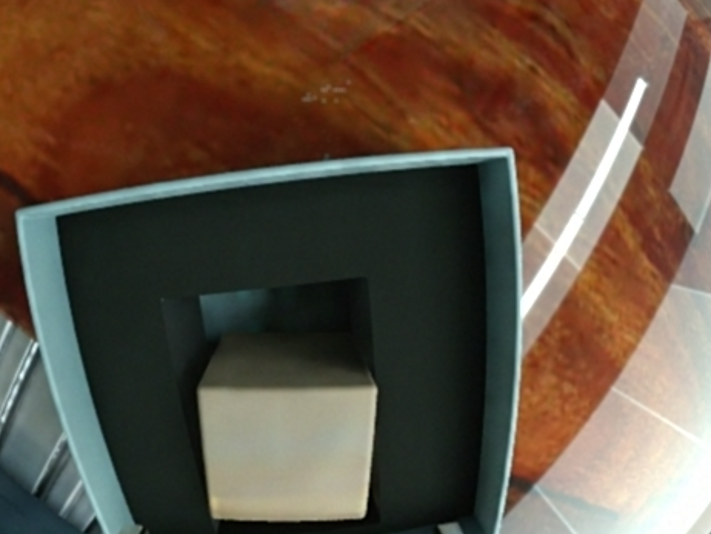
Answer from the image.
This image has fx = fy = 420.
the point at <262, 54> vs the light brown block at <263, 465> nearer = the light brown block at <263, 465>
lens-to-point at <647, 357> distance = 8.8 in
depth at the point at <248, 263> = 4.8 in
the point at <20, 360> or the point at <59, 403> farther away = the point at <20, 360>
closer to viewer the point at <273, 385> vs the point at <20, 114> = the point at <273, 385>
